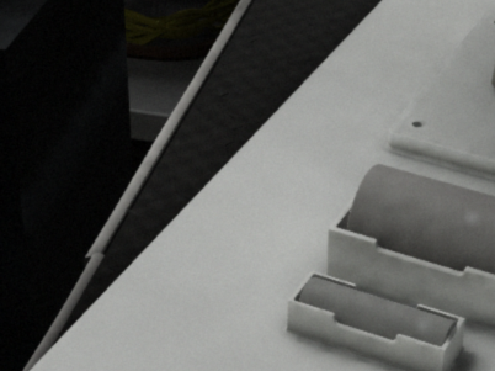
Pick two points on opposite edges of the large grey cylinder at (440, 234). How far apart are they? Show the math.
Physical size ~ 2.8 cm
Edges: (433, 263), (455, 185)
Apparent size = sqrt((455 - 433)**2 + (263 - 185)**2) = 81 px
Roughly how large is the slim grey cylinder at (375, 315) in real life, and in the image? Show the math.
Physical size ~ 5.0 cm
Edges: (301, 292), (448, 338)
Apparent size = sqrt((448 - 301)**2 + (338 - 292)**2) = 154 px
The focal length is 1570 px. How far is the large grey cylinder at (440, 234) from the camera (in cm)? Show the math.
Depth = focal length * physical size / apparent size = 1570 * 2.8 / 81 = 54.3 cm
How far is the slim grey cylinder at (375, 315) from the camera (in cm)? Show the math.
Depth = focal length * physical size / apparent size = 1570 * 5.0 / 154 = 51.0 cm
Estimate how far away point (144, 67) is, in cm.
197.1
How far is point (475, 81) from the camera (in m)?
0.62
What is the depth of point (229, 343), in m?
0.50
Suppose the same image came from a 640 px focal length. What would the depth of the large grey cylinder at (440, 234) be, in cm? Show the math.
Depth = focal length * physical size / apparent size = 640 * 2.8 / 81 = 22.1 cm
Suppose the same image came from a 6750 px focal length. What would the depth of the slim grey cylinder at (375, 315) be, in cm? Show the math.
Depth = focal length * physical size / apparent size = 6750 * 5.0 / 154 = 219.2 cm
